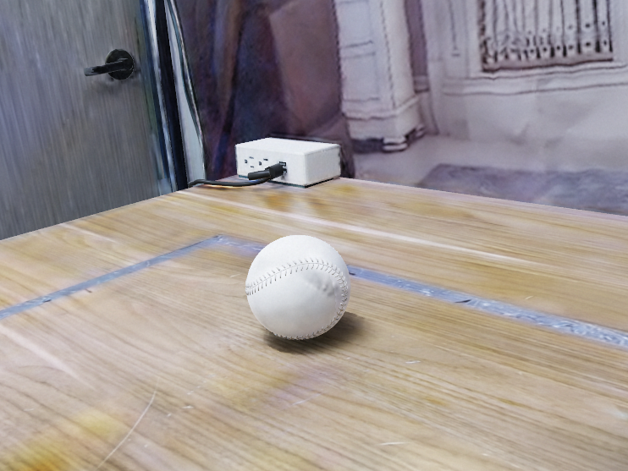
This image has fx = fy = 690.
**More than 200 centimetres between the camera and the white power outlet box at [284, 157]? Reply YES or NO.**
NO

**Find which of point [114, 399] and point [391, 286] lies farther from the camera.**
point [391, 286]

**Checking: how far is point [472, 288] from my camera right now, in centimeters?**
54.9

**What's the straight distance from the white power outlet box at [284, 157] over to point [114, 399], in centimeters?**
53.8

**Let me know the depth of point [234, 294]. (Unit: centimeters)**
57.4

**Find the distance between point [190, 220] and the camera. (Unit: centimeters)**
80.0

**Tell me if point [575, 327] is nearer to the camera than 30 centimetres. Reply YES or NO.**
NO

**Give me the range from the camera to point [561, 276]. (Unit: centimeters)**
55.9

